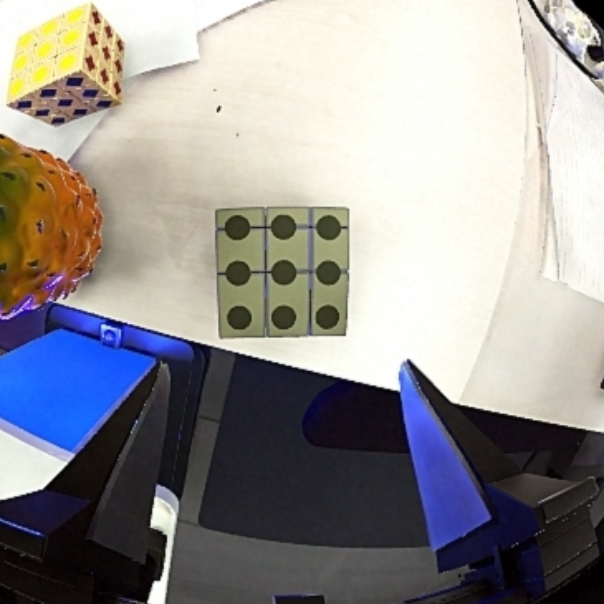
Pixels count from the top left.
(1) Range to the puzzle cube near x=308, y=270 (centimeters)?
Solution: 13.3 cm.
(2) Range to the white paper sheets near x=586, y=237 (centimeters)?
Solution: 21.0 cm.
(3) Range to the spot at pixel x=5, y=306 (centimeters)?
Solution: 9.4 cm.
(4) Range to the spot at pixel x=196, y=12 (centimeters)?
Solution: 14.7 cm.
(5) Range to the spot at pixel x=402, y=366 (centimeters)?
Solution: 11.1 cm.
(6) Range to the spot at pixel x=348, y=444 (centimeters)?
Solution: 53.5 cm.
